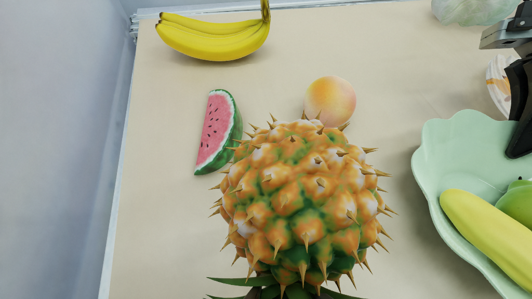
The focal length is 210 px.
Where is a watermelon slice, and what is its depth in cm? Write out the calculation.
Pixel: (218, 125)
Edge pixels: (202, 131), (242, 138)
Apparent size = √((242 − 202)² + (138 − 131)²) = 41 px
Physical size ≈ 6.1 cm
Distance = focal length × physical size / apparent size = 210 × 6.1 / 41 = 31.2 cm
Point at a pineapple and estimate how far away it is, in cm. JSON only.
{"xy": [285, 206], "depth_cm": 8.2}
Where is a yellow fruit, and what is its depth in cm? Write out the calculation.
Pixel: (510, 235)
Edge pixels: (480, 250), (510, 217)
Apparent size = √((510 − 480)² + (250 − 217)²) = 45 px
Physical size ≈ 4.5 cm
Distance = focal length × physical size / apparent size = 210 × 4.5 / 45 = 21.0 cm
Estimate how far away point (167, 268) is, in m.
0.221
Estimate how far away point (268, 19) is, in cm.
34.6
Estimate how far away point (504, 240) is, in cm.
20.0
